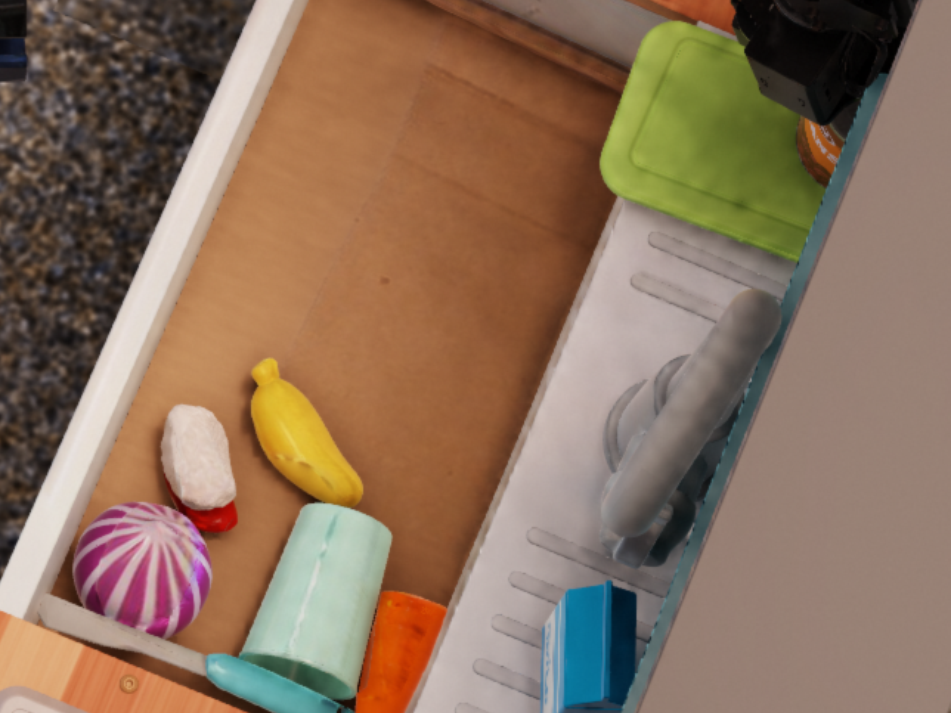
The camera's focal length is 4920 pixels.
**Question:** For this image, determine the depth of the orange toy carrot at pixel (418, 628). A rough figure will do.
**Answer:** Looks like 6 feet.

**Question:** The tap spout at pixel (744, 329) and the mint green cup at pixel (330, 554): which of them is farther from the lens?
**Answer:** The mint green cup, I'd say.

